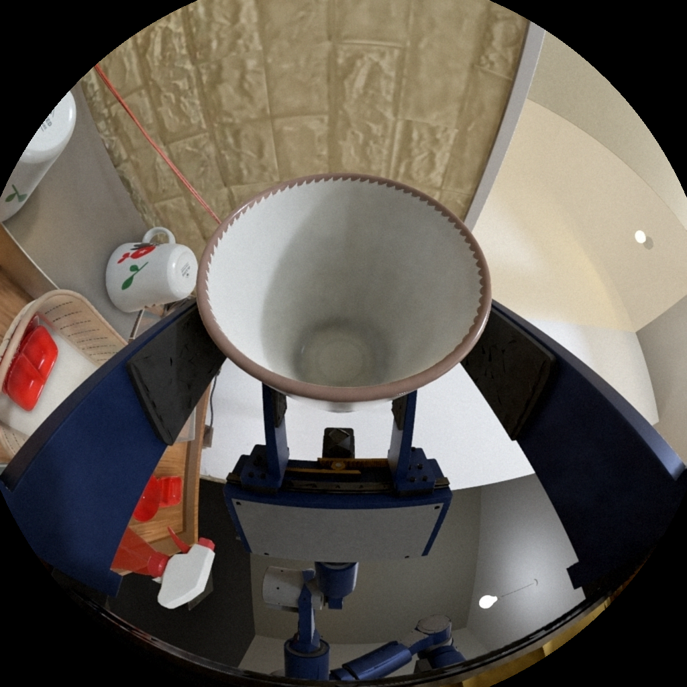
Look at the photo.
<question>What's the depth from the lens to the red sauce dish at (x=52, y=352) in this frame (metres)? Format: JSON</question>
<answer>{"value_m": 0.156}</answer>
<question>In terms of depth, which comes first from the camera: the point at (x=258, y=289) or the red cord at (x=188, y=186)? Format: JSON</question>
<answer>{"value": "point at (x=258, y=289)"}</answer>
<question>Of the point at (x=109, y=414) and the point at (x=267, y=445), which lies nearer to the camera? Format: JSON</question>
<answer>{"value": "point at (x=109, y=414)"}</answer>
